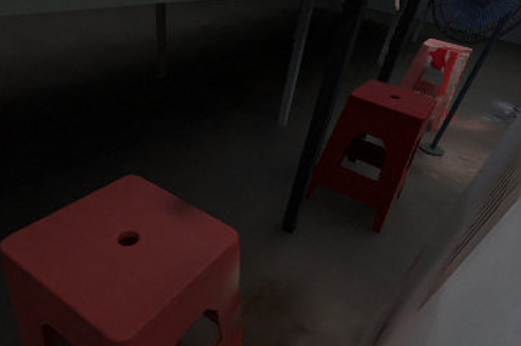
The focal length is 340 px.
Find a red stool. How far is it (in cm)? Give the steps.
Location: (441, 55)
Endpoints: (407, 71), (454, 91)
Apparent size = sqrt((454 - 407)^2 + (91 - 71)^2) = 51 px
True size: about 29.6 cm
Distance from the camera = focal length * true size / apparent size = 340 * 29.6 / 51 = 197.3 cm
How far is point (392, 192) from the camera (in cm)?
122.4
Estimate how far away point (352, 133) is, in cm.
121.3
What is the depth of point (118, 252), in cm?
50.1
